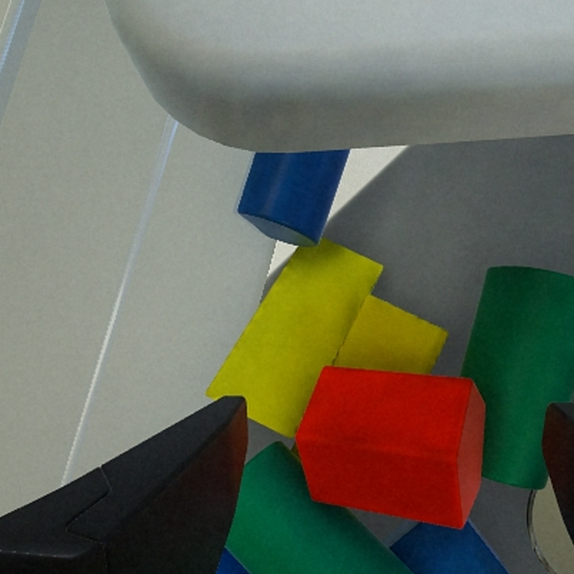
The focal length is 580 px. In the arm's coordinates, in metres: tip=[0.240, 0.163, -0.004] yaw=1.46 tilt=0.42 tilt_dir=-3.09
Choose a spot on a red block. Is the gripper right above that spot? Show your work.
Red block: pixel (397, 450)
Going straight down, the gripper lands at: (393, 412)
Error right in the image ≈ 0.001 m
Error up in the image ≈ -0.008 m
Image right, in the arm's axes = (cos(yaw), sin(yaw)) = (cos(1.46), sin(1.46)) = (0.111, 0.994)
Image up, in the arm's axes = (-sin(yaw), cos(yaw)) = (-0.994, 0.111)
Move = error right × image right + error up × image up = 0.001 × (0.111, 0.994) + (-0.008) × (-0.994, 0.111) = (0.008, 0.000) m
Goal = tip + move = (0.240, 0.163) + (0.008, 0.000) = (0.248, 0.163) m
Length of the move = √(0.008² + 0.000²) = 0.008 m
Lined up (within 0.02 m)? 0.008 < 0.02, so yes
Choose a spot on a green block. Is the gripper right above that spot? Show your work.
Green block: pixel (319, 547)
Going straight down, the gripper lands at: (393, 412)
Error right in the image ≈ -0.018 m
Error up in the image ≈ -0.035 m
Image right, in the arm's axes = (cos(yaw), sin(yaw)) = (cos(1.46), sin(1.46)) = (0.111, 0.994)
Image up, in the arm's axes = (-sin(yaw), cos(yaw)) = (-0.994, 0.111)
Move = error right × image right + error up × image up = -0.018 × (0.111, 0.994) + (-0.035) × (-0.994, 0.111) = (0.033, -0.022) m
Goal = tip + move = (0.240, 0.163) + (0.033, -0.022) = (0.273, 0.141) m
Length of the move = √(0.033² + (-0.022)²) = 0.040 m
Lined up (within 0.02 m)? 0.040 ≥ 0.02, so no
